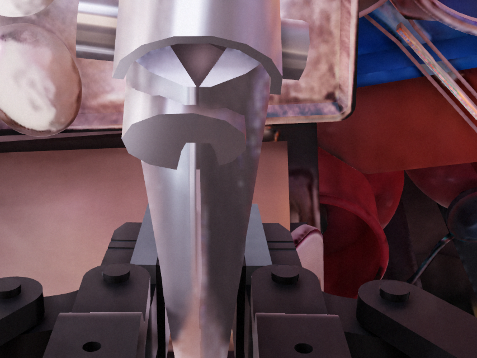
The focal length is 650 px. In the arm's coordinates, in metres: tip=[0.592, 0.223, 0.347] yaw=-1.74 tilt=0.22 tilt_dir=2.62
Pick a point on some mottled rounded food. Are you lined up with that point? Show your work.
Mottled rounded food: pixel (46, 83)
Where the gripper would land: above the picture
Gap right in the picture ≈ -0.148 m
Gap up in the picture ≈ -0.092 m
Picture right, in the arm's axes = (cos(yaw), sin(yaw)) = (cos(-1.74), sin(-1.74)) = (-0.168, -0.986)
Picture up, in the arm's axes = (-sin(yaw), cos(yaw)) = (0.986, -0.168)
Move = gap right · picture right + gap up · picture up = -0.148 · (-0.168, -0.986) + (-0.092) · (0.986, -0.168) = (-0.066, 0.161) m
New position = tip + move = (0.592, 0.223) + (-0.066, 0.161) = (0.526, 0.384) m
Distance to move = √((-0.066)² + 0.161²) = 0.174 m
Lined up (within 0.02 m)? 0.174 ≥ 0.02, so no
